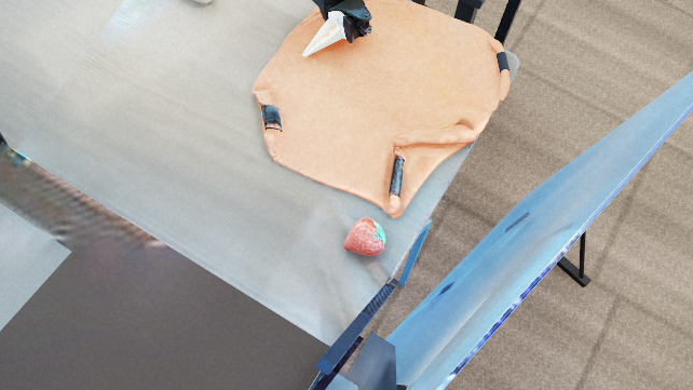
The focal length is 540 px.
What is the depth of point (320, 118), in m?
0.642
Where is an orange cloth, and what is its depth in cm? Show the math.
Pixel: (438, 63)
Edge pixels: (279, 48), (473, 140)
Span in the image = sqrt((473 - 279)^2 + (140 - 48)^2) = 215 px
Actual span: about 26.9 cm
Distance from the camera = focal length * actual span / span in the image = 540 * 26.9 / 215 = 67.6 cm
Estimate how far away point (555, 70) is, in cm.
162.8
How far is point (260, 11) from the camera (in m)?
0.696
